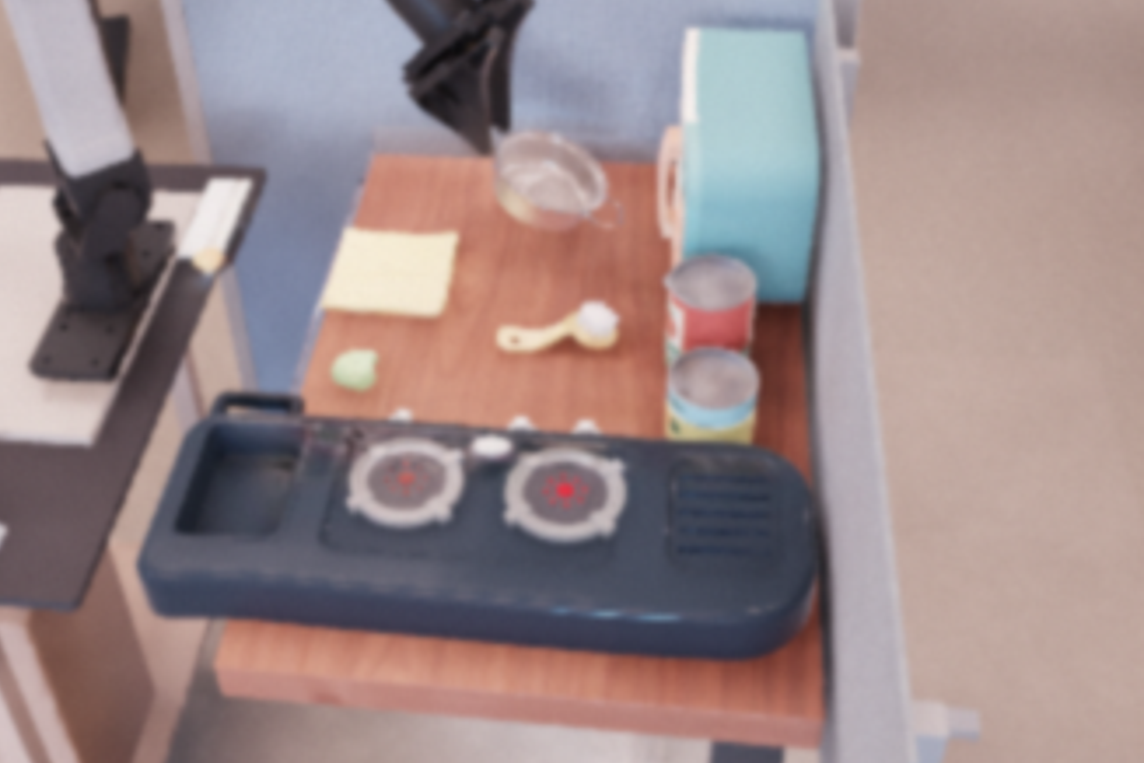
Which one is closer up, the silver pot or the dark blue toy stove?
dark blue toy stove

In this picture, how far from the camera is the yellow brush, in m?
1.16

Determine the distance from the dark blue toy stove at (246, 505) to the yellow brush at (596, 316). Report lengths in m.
0.32

